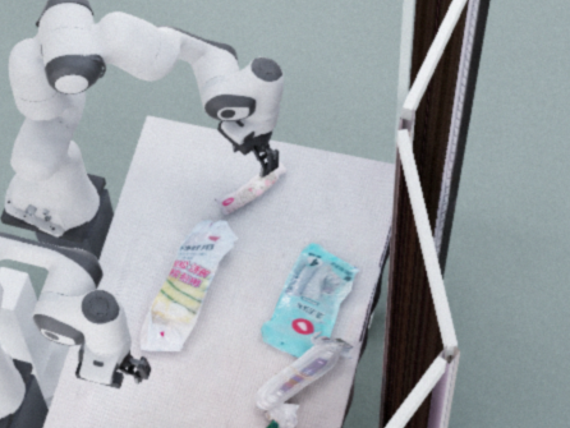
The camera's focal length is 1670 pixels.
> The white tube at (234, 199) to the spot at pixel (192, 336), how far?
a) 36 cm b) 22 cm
a)
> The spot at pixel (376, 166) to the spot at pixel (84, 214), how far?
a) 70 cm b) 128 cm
a)
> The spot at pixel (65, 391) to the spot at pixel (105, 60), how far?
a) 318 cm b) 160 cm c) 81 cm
c)
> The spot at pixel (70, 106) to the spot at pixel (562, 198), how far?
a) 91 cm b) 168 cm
b)
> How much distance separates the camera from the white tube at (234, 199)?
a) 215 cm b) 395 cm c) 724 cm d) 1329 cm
b)
